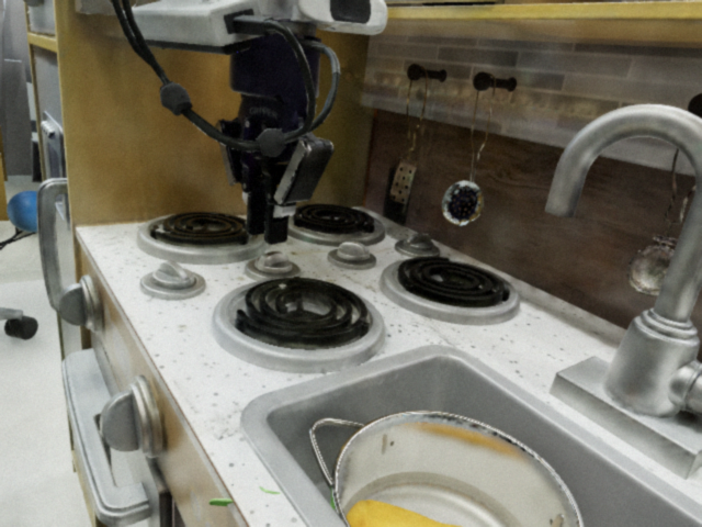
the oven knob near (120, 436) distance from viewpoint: 34.8 cm
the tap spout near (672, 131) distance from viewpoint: 28.5 cm
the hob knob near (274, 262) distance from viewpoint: 48.6 cm
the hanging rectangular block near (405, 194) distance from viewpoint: 59.3 cm
